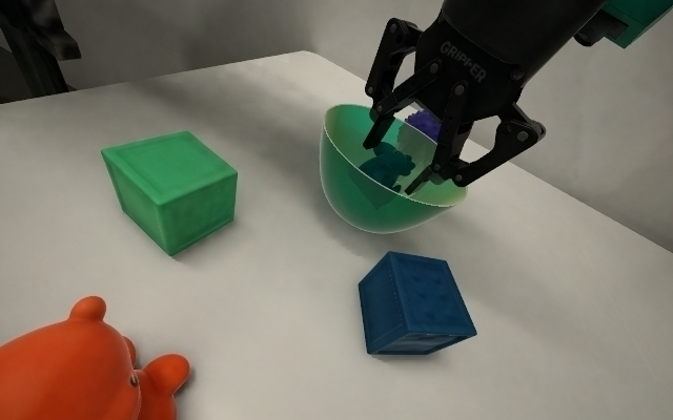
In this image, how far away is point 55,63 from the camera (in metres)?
0.24

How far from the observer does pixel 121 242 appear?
0.522 feet

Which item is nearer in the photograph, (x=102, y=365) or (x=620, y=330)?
(x=102, y=365)

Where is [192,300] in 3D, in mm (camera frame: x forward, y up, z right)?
(152, -59, -93)

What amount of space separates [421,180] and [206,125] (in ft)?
0.81

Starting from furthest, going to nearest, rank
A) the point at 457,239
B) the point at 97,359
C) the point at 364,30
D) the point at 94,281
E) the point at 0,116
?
the point at 364,30 → the point at 457,239 → the point at 0,116 → the point at 94,281 → the point at 97,359

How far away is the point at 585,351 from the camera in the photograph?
0.26m

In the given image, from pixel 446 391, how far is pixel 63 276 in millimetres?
259

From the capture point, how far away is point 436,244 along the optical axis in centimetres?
28.6

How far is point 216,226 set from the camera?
0.19m

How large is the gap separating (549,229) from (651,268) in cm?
29.8

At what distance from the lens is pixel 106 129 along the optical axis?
0.22 m

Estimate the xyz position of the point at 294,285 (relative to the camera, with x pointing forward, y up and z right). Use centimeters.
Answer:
(18.4, -5.9, -3.3)

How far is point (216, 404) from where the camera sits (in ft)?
0.41

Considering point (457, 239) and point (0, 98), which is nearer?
point (457, 239)

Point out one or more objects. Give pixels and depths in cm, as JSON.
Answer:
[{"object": "dark blue block", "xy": [434, 315], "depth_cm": 14.9}, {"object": "green block", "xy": [196, 200], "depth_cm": 15.0}]

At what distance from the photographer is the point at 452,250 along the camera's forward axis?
0.29m

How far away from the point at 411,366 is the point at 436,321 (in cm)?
5.6
